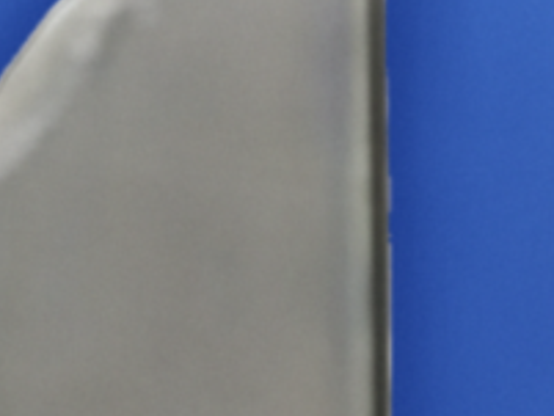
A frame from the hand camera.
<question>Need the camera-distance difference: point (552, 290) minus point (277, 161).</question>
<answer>3.0 cm</answer>
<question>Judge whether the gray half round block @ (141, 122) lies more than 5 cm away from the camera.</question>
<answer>yes</answer>
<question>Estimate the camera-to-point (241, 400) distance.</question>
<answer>11.9 cm</answer>
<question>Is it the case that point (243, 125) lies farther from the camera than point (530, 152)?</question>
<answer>no</answer>
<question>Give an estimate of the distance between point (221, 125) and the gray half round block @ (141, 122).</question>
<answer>0.8 cm</answer>
